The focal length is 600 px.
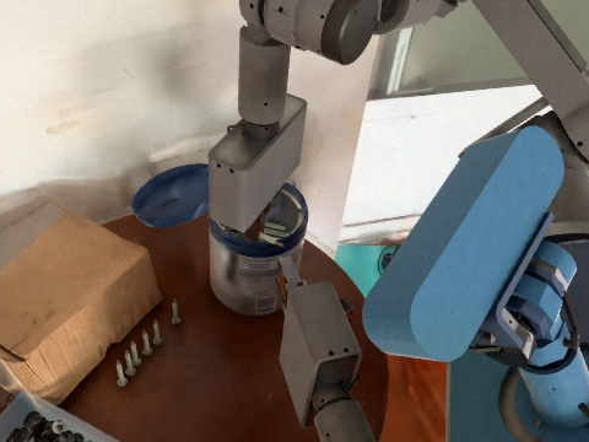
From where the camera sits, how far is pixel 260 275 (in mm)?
808

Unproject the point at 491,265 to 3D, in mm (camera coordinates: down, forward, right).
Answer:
(24, 321, 104)

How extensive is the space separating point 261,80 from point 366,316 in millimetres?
289

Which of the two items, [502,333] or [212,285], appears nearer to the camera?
[502,333]

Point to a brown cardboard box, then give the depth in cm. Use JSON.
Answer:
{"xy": [30, 318], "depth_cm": 71.8}

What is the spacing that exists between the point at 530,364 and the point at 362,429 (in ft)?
0.69

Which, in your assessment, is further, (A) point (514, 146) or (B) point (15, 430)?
(B) point (15, 430)

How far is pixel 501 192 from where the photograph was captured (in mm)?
331

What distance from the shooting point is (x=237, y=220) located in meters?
0.61

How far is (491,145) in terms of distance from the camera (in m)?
0.36

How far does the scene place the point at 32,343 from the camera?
69.5 cm

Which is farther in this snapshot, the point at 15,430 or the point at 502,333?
the point at 15,430

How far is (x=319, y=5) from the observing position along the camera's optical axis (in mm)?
457

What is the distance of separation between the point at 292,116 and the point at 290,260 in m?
0.16

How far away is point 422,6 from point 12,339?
0.59m

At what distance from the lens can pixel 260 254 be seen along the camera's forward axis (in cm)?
77.5

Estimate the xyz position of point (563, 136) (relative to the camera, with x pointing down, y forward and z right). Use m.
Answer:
(-0.096, 0.692, 0.307)

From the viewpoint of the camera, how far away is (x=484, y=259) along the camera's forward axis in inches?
12.57
